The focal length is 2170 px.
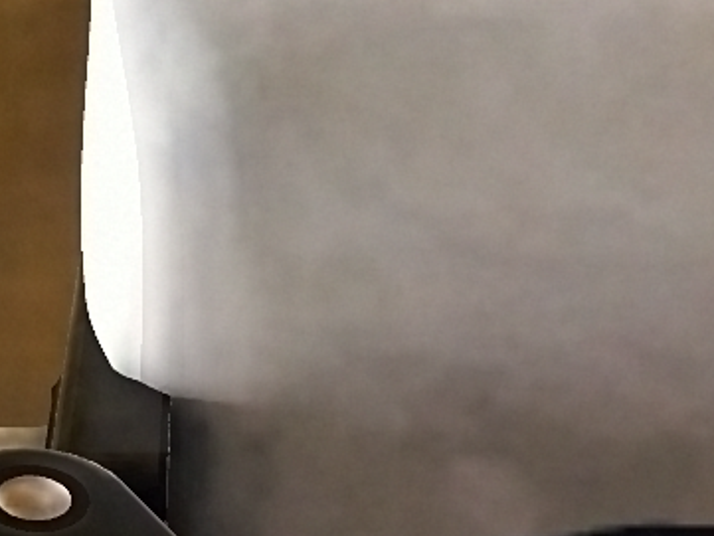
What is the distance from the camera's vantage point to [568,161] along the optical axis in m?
0.130

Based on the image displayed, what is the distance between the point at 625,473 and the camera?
13.8cm

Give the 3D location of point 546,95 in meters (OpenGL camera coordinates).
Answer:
(0.011, 0.010, -0.129)

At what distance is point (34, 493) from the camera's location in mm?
116

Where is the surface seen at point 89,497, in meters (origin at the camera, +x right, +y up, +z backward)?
(-0.014, -0.012, -0.117)

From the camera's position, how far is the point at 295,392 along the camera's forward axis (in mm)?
133

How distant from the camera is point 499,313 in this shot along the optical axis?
0.133 metres

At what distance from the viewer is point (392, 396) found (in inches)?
5.28

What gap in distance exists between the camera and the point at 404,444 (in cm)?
13.6

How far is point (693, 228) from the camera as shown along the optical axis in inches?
5.22

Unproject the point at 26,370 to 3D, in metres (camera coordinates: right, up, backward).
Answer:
(-0.043, -0.013, -0.279)

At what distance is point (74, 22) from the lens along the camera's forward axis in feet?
0.854
